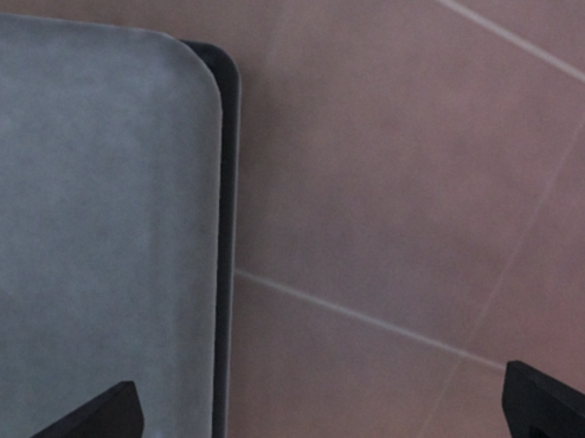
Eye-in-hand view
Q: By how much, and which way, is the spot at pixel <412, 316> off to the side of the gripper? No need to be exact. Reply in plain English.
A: Probably 10 centimeters right.
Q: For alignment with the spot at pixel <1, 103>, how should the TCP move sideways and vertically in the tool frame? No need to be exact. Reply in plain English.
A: Move the gripper 15 centimeters left and 5 centimeters up.
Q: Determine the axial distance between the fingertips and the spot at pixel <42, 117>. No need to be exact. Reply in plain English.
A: About 14 centimeters.
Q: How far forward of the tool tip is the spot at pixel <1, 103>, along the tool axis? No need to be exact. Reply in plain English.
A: About 14 centimeters along the axis.
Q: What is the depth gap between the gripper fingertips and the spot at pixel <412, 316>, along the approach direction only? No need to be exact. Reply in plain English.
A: About 31 centimeters.
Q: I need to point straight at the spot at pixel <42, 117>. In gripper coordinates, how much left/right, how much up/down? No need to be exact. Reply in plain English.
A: The in-plane displacement from the gripper axis to the spot at pixel <42, 117> amounts to 13 centimeters left and 4 centimeters up.
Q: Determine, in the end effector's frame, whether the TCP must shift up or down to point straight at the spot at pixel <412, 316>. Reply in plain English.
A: To aim directly at the spot at pixel <412, 316>, the end effector must shift, in its own frame, down.
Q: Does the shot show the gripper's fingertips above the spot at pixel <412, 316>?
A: No.
